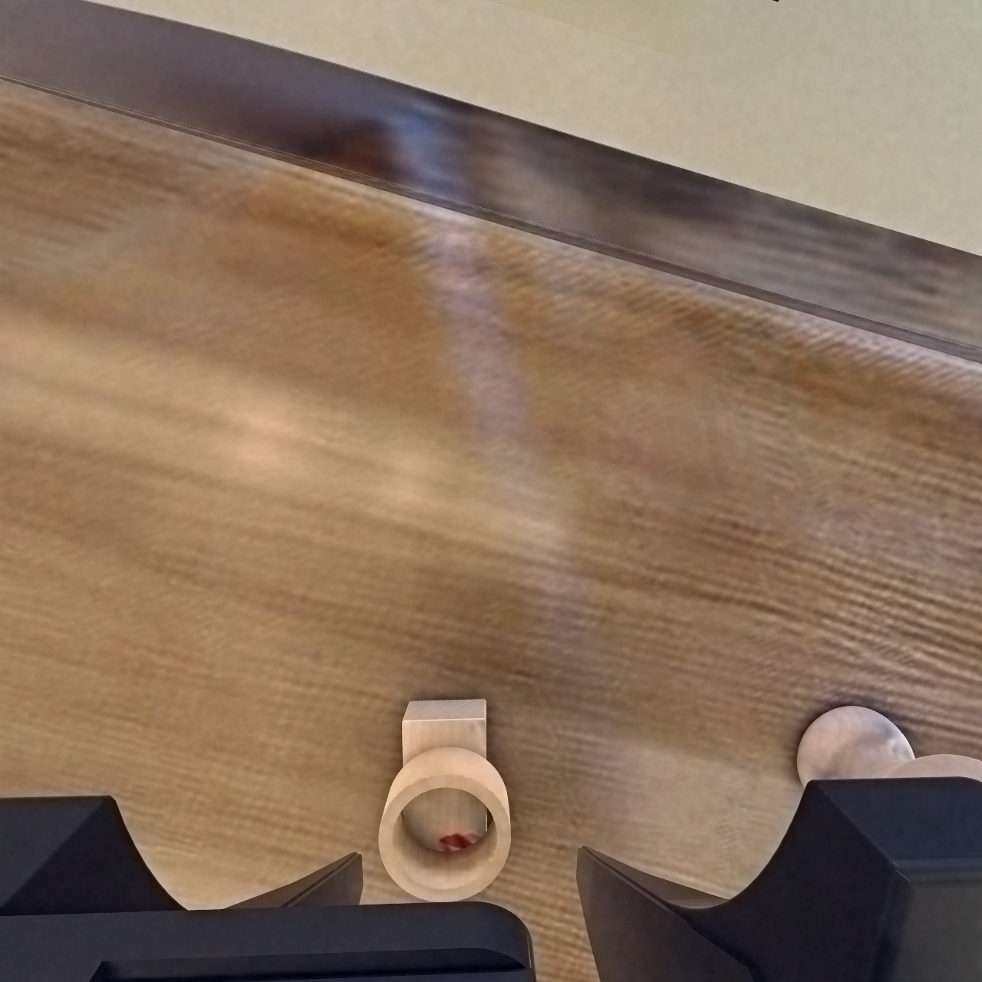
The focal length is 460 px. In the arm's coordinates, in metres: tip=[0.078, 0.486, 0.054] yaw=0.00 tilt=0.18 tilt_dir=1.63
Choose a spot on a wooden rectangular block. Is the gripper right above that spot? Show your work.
Wooden rectangular block: at (456, 716)
Spot straight below the gripper: (472, 796)
Error right in the image ≈ -0.005 m
Error up in the image ≈ 0.027 m
Image right, in the arm's axes = (cos(yaw), sin(yaw)) = (cos(0.00), sin(0.00)) = (1.000, 0.000)
Image up, in the arm's axes = (-sin(yaw), cos(yaw)) = (0.000, 1.000)
Move = error right · image right + error up · image up = -0.005 · (1.000, 0.000) + 0.027 · (0.000, 1.000) = (-0.005, 0.027) m
Target = tip + move = (0.078, 0.486) + (-0.005, 0.027) = (0.073, 0.513) m
Distance to move = √((-0.005)² + 0.027²) = 0.027 m
Lined up (within 0.02 m)? 0.027 ≥ 0.02, so no
